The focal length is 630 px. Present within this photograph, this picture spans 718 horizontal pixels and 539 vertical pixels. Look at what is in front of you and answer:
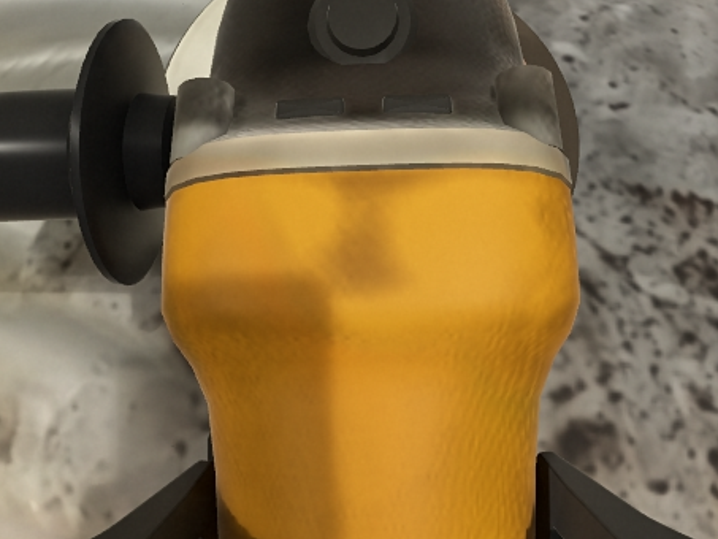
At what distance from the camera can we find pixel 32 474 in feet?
0.661

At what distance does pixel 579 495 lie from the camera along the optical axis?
86mm

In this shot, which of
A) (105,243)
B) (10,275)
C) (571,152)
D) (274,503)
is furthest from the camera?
(10,275)

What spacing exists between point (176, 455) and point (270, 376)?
135 millimetres

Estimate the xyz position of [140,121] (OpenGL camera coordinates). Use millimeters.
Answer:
(-44, 30, -119)

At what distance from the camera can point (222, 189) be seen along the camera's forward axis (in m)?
0.090

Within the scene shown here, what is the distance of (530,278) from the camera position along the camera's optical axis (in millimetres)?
85

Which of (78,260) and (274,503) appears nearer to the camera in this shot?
(274,503)

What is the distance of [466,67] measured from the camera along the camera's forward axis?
10.2 cm

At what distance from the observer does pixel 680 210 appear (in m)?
0.231

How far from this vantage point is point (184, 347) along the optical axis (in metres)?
0.094

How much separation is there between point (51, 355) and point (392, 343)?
18.1 centimetres

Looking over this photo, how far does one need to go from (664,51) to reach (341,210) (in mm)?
248

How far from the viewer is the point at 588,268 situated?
0.734 feet

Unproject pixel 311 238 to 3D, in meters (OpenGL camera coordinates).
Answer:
(-0.007, 0.004, -0.086)

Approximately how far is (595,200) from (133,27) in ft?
0.596

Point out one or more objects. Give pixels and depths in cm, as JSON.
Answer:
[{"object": "yellow angle grinder", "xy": [412, 305], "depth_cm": 8.4}]

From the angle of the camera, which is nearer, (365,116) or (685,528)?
(365,116)
